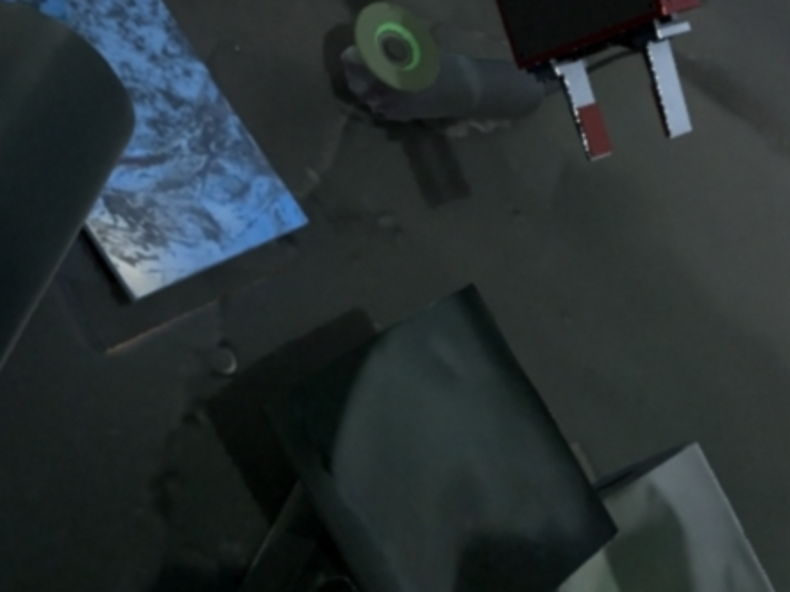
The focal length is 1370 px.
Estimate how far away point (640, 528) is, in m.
1.10
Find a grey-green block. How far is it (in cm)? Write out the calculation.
Pixel: (465, 444)
Edges: (334, 541), (551, 415)
Size in the image = √((551 - 334)² + (541 - 415)²) = 251 px
True size ≈ 19.0 cm
Depth = focal length × true size / size in the image = 1370 × 19.0 / 251 = 103.7 cm
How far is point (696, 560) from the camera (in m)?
1.10
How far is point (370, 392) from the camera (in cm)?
98.7
